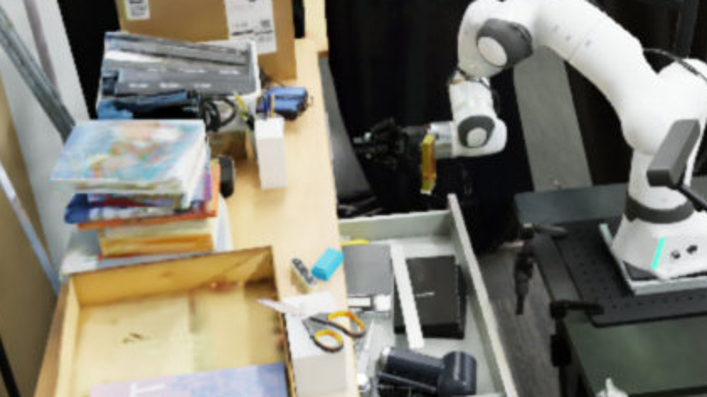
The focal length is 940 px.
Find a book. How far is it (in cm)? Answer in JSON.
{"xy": [113, 150], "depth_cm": 161.8}
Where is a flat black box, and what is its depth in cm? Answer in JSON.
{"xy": [436, 313], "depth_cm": 176.7}
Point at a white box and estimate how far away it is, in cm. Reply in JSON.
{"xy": [322, 370], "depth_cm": 143.5}
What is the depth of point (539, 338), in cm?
285.8
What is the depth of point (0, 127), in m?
2.282
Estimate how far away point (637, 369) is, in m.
1.690
